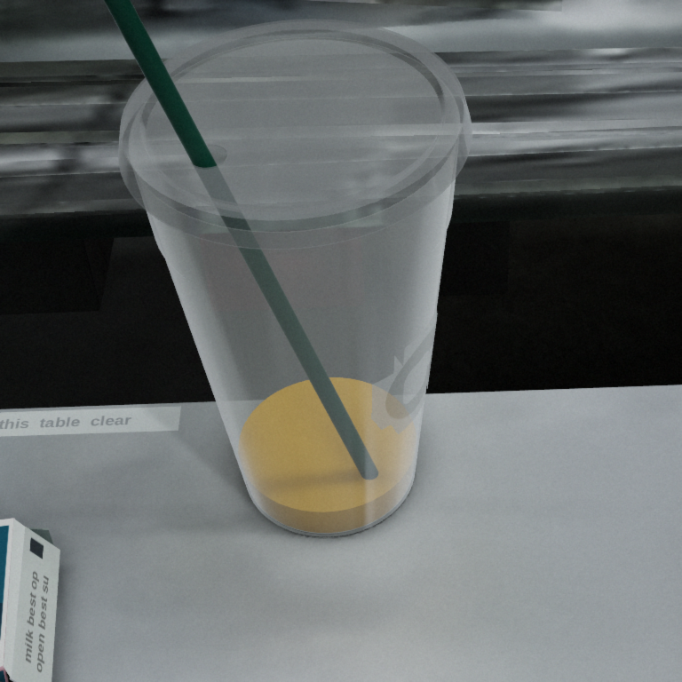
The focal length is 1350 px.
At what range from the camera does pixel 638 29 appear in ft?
2.330

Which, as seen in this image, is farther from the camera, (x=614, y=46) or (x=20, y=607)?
(x=614, y=46)

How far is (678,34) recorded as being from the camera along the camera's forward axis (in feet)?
2.316

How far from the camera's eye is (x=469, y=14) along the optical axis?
72.6cm

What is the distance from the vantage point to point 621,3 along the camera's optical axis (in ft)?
2.392

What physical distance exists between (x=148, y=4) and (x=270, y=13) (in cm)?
6.9

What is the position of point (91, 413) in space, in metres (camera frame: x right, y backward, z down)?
(-0.099, -0.537, 0.029)

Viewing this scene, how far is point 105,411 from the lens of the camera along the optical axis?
1.762ft

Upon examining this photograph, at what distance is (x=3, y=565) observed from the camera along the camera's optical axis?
45.8 cm

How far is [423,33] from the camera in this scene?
714mm

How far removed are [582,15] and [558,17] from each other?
13mm

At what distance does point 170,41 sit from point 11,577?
35.5 centimetres

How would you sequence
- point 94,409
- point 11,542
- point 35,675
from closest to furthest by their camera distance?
point 35,675, point 11,542, point 94,409

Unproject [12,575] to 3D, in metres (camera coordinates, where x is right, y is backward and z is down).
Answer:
(-0.110, -0.455, 0.079)

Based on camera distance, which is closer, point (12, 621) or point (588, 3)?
point (12, 621)

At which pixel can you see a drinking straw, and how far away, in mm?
[154, 65], 364 mm

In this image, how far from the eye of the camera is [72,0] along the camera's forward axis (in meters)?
0.750

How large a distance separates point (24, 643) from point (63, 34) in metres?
0.391
